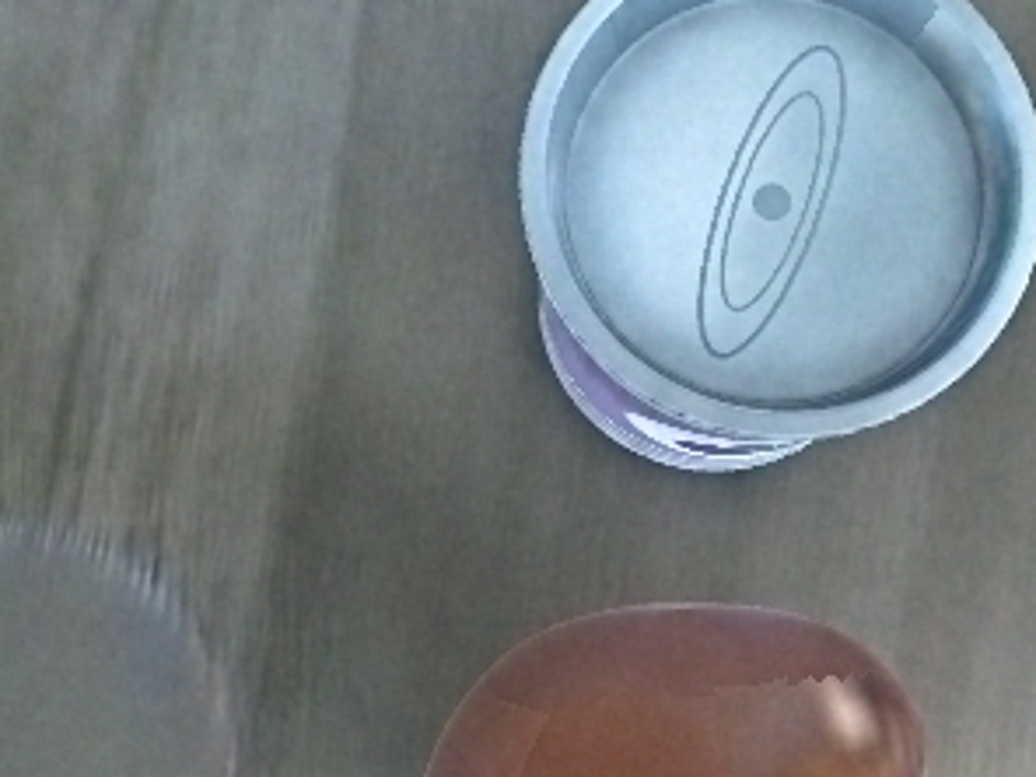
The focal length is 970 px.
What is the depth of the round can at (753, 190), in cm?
11.8
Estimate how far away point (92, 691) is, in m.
0.169
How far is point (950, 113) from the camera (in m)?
0.125
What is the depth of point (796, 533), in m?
0.176
